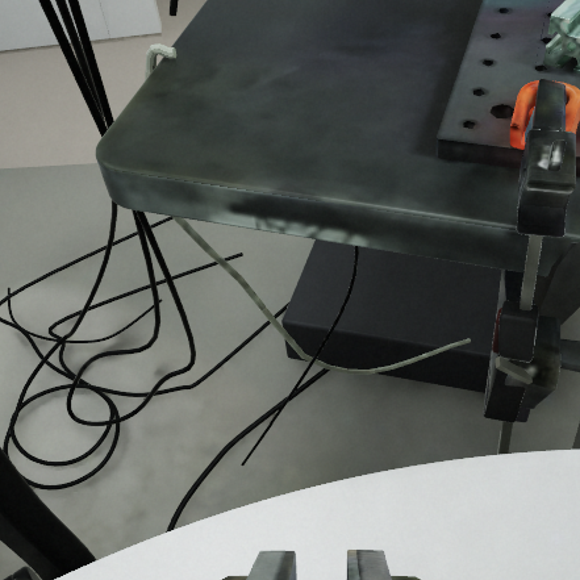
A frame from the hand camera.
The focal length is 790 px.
(1) Report the depth value at point x=221, y=442.
Options: 83 centimeters | 121 centimeters
Solution: 121 centimeters
(2) how far apart point x=513, y=136 and point x=221, y=442
Options: 95 centimeters | 59 centimeters
Solution: 95 centimeters
(3) Is point x=439, y=514 set back farther from the camera than point x=472, y=409?
Options: Yes | No
Solution: No
(4) If I drew a straight line from point x=472, y=409 to point x=439, y=514, how long would it be?
Options: 94 centimeters | 138 centimeters
Solution: 94 centimeters
(5) How far off is point x=545, y=549 from whoever took this picture?
Options: 8 centimeters | 4 centimeters | 28 centimeters | 15 centimeters
Solution: 28 centimeters
(6) Which has the larger depth value, point x=513, y=136 or point x=345, y=429?
Options: point x=345, y=429 | point x=513, y=136
Solution: point x=345, y=429
(7) From the camera, how far is point x=528, y=145?
Options: 29 centimeters | 63 centimeters | 6 centimeters | 13 centimeters
Solution: 29 centimeters
(8) Taking depth into account, what's the distance between point x=545, y=549 and point x=345, y=429?
Options: 45 centimeters | 22 centimeters | 93 centimeters
Solution: 93 centimeters
